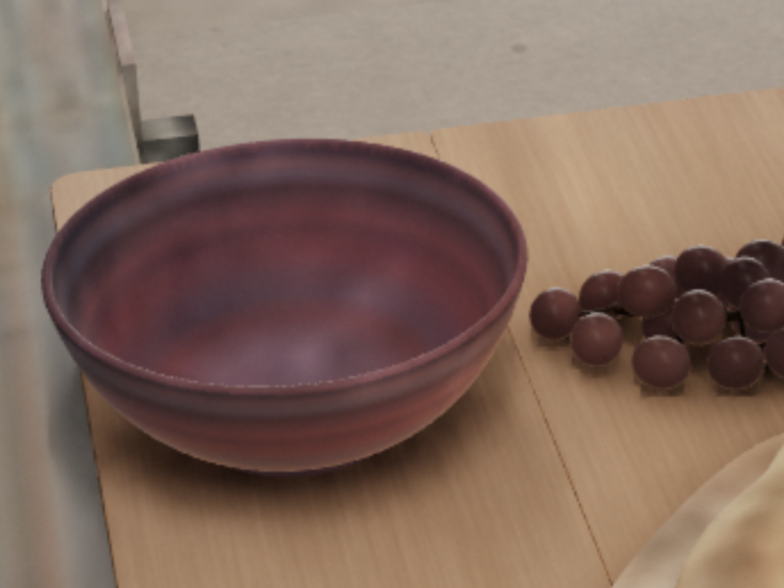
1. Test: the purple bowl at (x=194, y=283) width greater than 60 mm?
Yes
